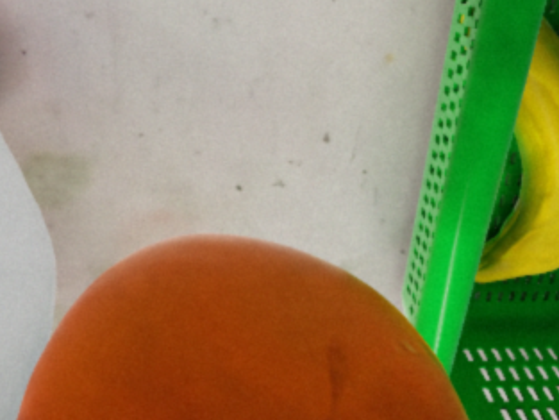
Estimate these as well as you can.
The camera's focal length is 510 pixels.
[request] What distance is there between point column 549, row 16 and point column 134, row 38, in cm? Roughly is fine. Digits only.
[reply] 18
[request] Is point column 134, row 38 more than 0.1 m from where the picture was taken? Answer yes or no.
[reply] Yes
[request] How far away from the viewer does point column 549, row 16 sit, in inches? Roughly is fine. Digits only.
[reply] 9
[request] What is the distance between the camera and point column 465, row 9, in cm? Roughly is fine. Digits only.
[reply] 21
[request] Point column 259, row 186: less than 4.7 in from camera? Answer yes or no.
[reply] No
